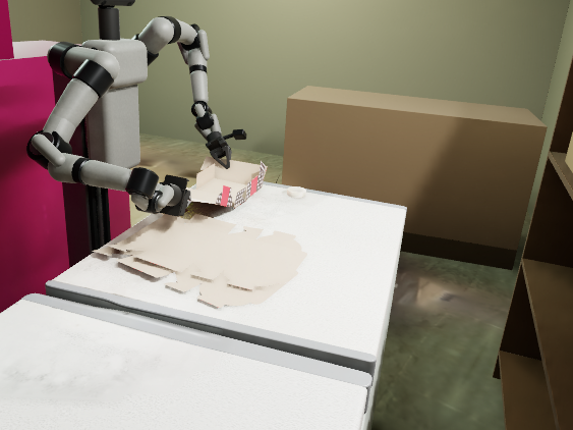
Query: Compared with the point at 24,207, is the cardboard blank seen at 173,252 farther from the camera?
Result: No
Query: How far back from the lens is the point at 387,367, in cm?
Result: Around 222 cm
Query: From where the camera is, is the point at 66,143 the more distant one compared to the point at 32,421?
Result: Yes
